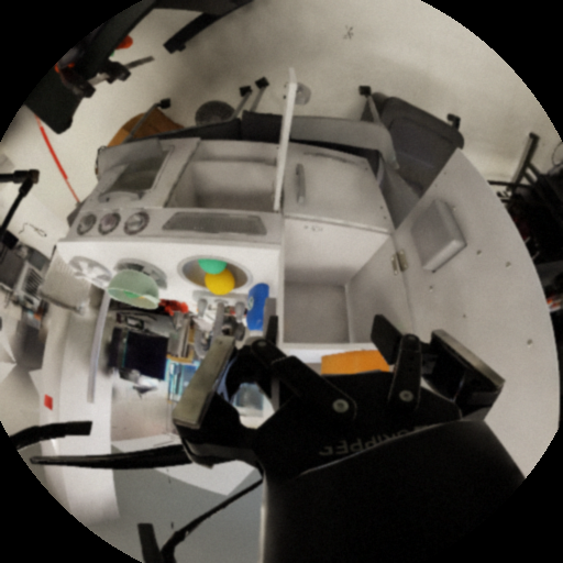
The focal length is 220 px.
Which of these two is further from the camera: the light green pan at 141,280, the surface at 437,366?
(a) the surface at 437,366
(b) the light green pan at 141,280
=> b
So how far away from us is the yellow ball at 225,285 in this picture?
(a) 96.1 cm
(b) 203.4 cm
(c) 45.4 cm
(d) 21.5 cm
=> c
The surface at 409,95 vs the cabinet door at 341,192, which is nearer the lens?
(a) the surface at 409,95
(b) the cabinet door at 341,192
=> b
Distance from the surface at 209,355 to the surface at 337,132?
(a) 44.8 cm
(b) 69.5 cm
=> a
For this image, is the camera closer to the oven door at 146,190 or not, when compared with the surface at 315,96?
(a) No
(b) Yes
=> b
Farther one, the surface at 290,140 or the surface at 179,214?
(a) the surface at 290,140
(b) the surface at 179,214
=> a
